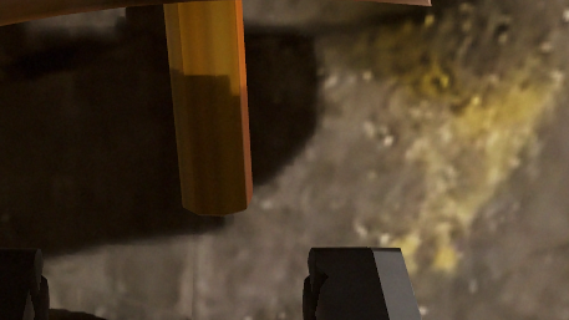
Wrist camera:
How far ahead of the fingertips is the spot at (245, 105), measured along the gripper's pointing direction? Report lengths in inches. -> 3.5 inches forward.
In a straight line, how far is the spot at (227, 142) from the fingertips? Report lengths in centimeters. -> approx 8.7 centimeters
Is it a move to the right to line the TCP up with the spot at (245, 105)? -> yes
